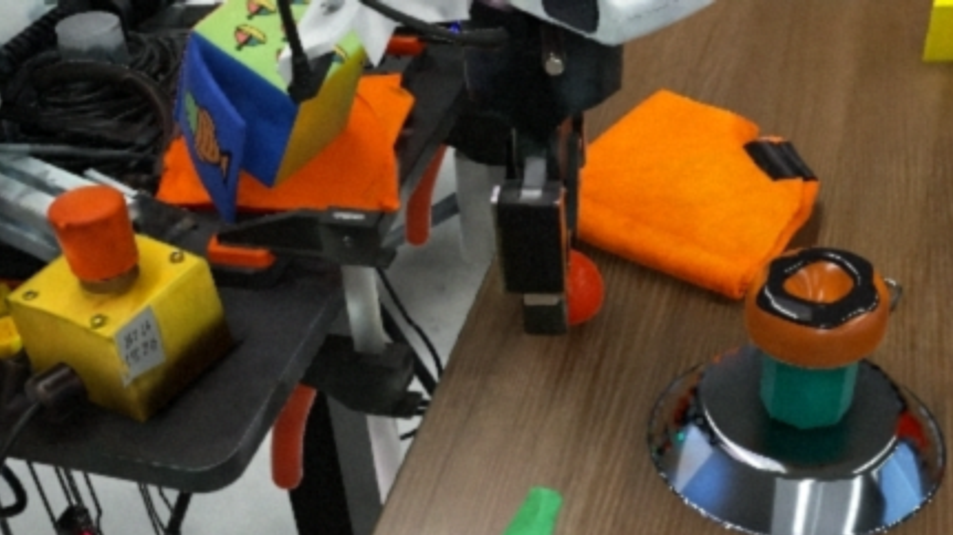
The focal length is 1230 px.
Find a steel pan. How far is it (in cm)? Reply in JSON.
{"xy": [699, 438], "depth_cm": 56.1}
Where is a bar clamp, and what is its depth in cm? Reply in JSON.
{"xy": [308, 233], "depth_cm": 68.1}
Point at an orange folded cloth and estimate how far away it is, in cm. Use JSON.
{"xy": [682, 191], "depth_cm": 71.2}
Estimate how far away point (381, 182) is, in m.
0.76
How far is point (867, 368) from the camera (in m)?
0.58
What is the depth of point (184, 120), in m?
0.72
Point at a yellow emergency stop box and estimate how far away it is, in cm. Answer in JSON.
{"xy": [98, 306], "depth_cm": 60.7}
